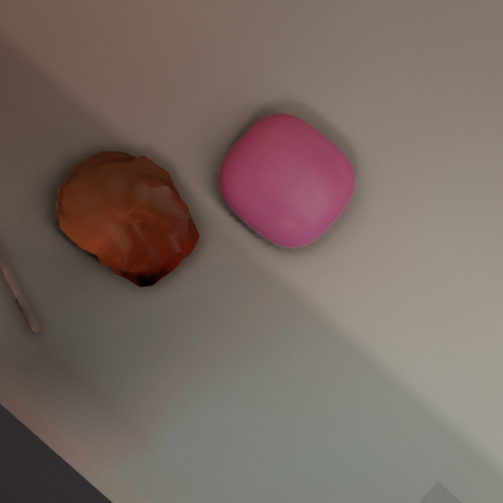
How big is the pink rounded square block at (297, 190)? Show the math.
Real size ≈ 7.8 cm
Edges: (240, 139), (333, 222)
Size in the image = √((333 − 240)² + (222 − 139)²) = 125 px
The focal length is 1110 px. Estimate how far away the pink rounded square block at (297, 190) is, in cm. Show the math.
Distance from the camera = focal length × real size / size in the image = 1110 × 7.8 / 125 = 69.3 cm
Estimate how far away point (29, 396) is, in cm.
69.8
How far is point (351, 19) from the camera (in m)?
0.740
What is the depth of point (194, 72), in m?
0.729
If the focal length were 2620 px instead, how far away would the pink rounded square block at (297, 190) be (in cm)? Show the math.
Distance from the camera = focal length × real size / size in the image = 2620 × 7.8 / 125 = 163.5 cm
